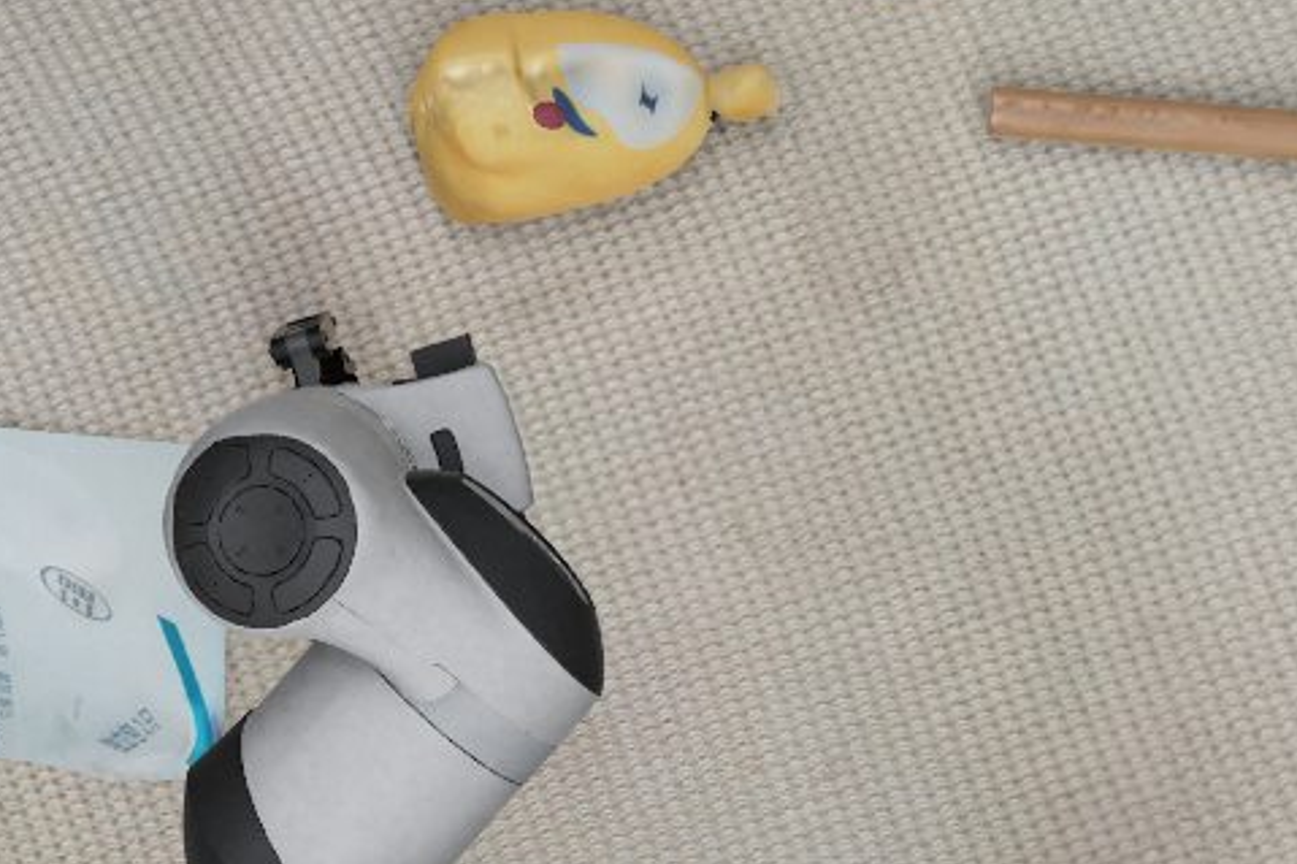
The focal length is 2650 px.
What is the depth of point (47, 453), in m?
1.486
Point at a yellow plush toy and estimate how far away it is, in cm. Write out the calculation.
Position in the image: (567, 98)
Edge pixels: (411, 130), (776, 78)
Span in pixels = √((776 − 411)² + (130 − 78)²) = 369 px
Real span ≈ 19.8 cm
Distance from the camera = focal length × real span / span in pixels = 2650 × 19.8 / 369 = 142.2 cm
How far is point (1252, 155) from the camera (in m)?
1.436
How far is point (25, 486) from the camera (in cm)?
148.0
